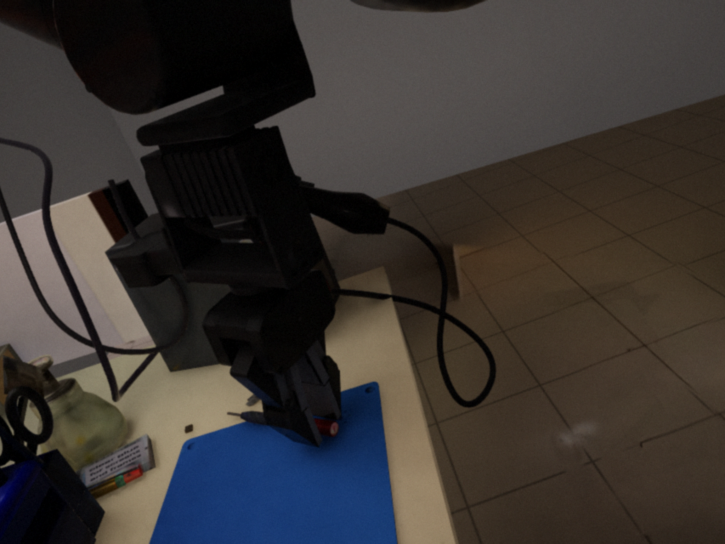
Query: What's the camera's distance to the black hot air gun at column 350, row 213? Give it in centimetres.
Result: 65.5 centimetres
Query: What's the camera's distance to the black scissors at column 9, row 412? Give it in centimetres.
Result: 42.7 centimetres
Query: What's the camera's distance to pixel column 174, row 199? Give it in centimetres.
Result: 37.5 centimetres
